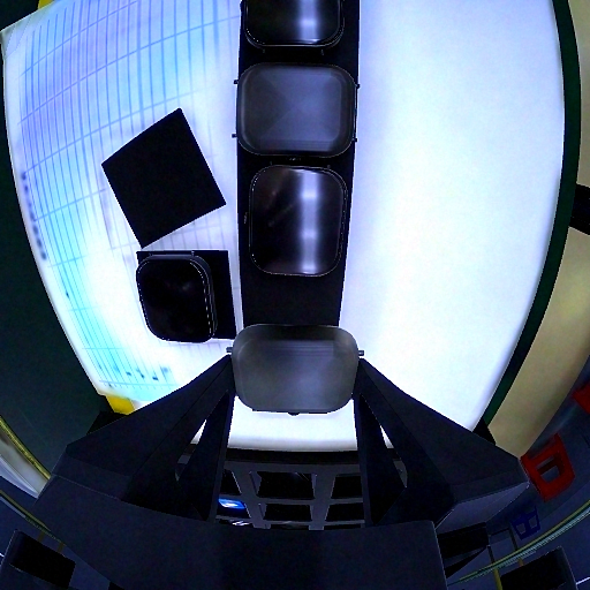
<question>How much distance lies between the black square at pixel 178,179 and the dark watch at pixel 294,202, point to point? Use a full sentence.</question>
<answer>From the black square at pixel 178,179 to the dark watch at pixel 294,202 it is 0.058 m.</answer>
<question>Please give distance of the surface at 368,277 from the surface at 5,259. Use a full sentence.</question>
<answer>The actual distance between the surface at 368,277 and the surface at 5,259 is close to 0.320 m.</answer>
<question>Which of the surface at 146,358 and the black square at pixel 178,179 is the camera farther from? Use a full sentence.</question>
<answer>Of the surface at 146,358 and the black square at pixel 178,179, the more distant from the viewpoint is the surface at 146,358.</answer>
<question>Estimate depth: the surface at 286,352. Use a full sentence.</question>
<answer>In this image, the depth of the surface at 286,352 is roughly 0.100 m.</answer>
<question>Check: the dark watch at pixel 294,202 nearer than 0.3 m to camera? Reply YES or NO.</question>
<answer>YES</answer>
